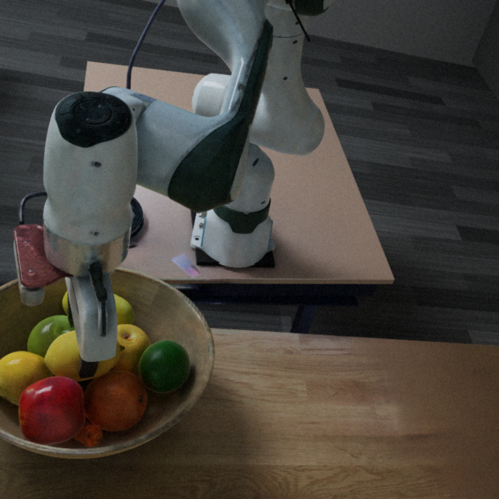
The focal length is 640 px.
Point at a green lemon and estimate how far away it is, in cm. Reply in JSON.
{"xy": [169, 371], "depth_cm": 82.7}
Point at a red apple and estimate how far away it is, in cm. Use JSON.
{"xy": [43, 401], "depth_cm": 74.1}
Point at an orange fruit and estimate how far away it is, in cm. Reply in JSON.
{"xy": [110, 397], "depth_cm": 79.3}
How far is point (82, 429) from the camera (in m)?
0.794
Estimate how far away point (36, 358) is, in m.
0.801
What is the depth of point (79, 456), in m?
0.722
